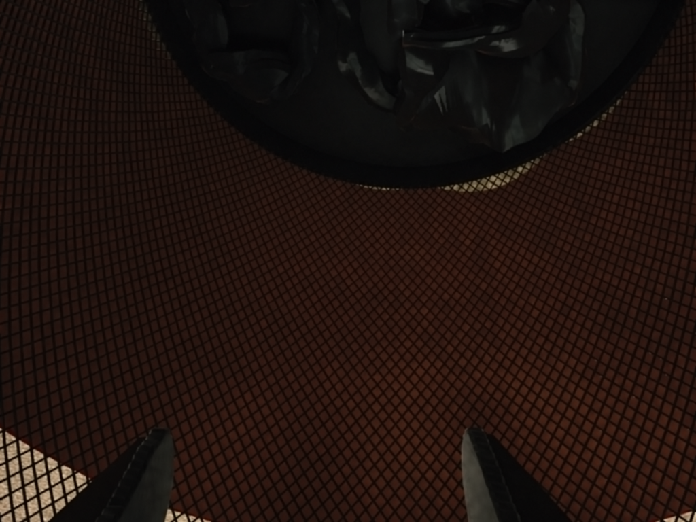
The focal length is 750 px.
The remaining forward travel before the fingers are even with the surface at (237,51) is 7.4 inches.
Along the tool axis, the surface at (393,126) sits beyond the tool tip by 8.2 inches.
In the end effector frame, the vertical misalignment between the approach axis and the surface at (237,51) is 0.9 inches up.
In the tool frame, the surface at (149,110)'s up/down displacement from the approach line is 0.3 inches up.
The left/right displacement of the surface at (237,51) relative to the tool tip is 1.4 inches left.
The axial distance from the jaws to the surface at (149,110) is 6.6 inches.
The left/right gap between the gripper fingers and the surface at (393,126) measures 0.8 inches right.
